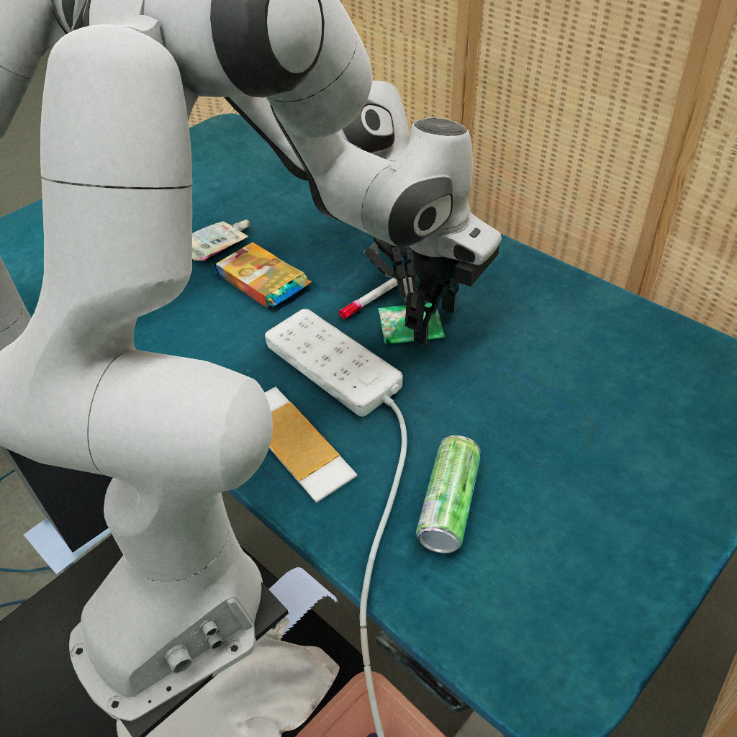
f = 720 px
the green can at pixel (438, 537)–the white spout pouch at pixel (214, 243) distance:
72.6 cm.
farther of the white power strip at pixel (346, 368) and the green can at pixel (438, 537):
The white power strip.
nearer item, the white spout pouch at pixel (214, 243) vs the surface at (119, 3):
The surface at (119, 3).
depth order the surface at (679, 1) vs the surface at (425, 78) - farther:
The surface at (425, 78).
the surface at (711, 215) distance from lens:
134.8 cm.
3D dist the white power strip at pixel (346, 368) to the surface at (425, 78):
89.7 cm.
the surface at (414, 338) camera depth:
111.7 cm.
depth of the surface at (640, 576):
85.9 cm.
